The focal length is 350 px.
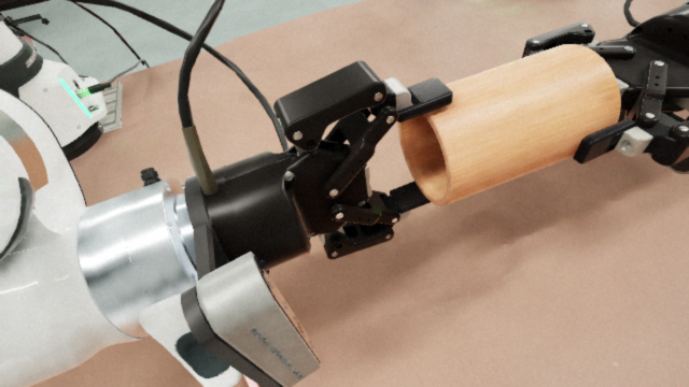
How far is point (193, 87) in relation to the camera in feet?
2.37

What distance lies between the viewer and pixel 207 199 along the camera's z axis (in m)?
0.20

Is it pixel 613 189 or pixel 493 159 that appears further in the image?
pixel 613 189

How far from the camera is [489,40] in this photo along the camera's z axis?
67.9cm

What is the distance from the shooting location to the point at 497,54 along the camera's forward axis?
25.45 inches

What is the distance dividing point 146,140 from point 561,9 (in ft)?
2.79

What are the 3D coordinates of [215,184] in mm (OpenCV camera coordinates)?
(-73, -5, 200)

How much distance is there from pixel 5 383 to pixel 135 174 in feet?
1.46

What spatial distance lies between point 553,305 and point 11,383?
16.79 inches

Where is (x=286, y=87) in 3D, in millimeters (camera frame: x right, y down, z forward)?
(-111, -204, 674)

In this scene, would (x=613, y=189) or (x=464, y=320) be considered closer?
(x=464, y=320)

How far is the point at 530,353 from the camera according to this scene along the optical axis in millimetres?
333

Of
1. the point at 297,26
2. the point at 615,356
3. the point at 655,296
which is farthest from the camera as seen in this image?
the point at 297,26

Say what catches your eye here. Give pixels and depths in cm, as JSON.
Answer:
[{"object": "brown wooden cup", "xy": [437, 146], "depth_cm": 28.8}]

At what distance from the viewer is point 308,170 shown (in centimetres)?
20.9

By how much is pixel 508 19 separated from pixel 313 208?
0.70 meters

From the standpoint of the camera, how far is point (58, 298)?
178 mm

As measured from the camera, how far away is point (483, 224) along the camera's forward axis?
427 millimetres
